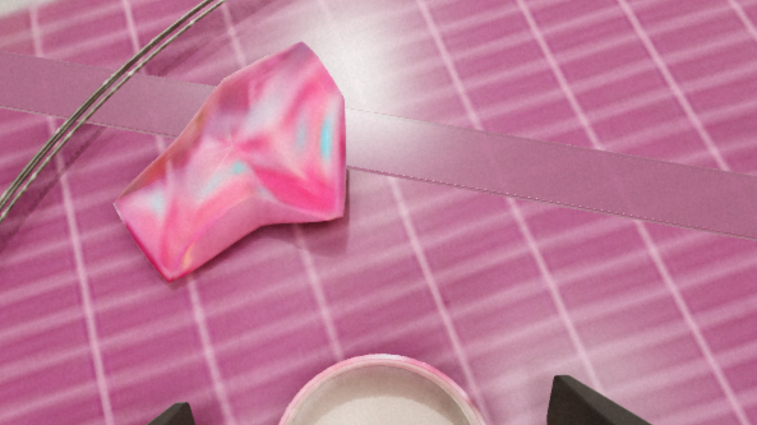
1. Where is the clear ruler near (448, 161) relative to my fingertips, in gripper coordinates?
The fingertips will meet the clear ruler near (448, 161) after a gripper-frame move of 2.4 centimetres to the right, 3.8 centimetres up and 6.0 centimetres forward.
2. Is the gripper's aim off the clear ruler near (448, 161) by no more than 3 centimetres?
nope
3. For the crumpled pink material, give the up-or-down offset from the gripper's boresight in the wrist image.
Moving 4.4 centimetres up aligns it.
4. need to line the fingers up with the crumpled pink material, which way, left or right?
For the crumpled pink material, it's left.
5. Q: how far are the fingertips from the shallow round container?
roughly 2.1 centimetres
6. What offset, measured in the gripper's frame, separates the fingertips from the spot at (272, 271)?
The move is 2.7 centimetres to the left, 1.2 centimetres up and 4.2 centimetres forward.
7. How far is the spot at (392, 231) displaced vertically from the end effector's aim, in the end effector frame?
Approximately 2.0 centimetres up.
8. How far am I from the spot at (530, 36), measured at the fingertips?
That's about 13.1 centimetres.
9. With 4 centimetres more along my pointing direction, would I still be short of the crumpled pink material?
yep
